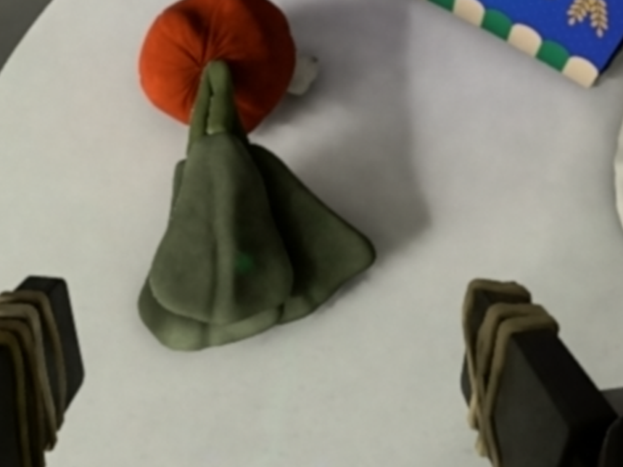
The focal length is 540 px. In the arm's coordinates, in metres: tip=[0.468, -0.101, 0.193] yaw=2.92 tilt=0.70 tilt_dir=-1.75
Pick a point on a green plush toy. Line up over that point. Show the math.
Green plush toy: at (231, 281)
Going straight down, the gripper lands at: (300, 376)
Error right in the picture ≈ -0.026 m
Error up in the picture ≈ 0.034 m
Picture right, in the arm's axes = (cos(yaw), sin(yaw)) = (cos(2.92), sin(2.92)) = (-0.976, 0.220)
Picture up, in the arm's axes = (-sin(yaw), cos(yaw)) = (-0.220, -0.976)
Move = error right * picture right + error up * picture up = -0.026 * (-0.976, 0.220) + 0.034 * (-0.220, -0.976) = (0.018, -0.039) m
Goal = tip + move = (0.468, -0.101) + (0.018, -0.039) = (0.486, -0.140) m
Length of the move = sqrt(0.018^2 + (-0.039)^2) = 0.043 m
Lined up before moving (within 0.02 m)? 0.043 >= 0.02, so no
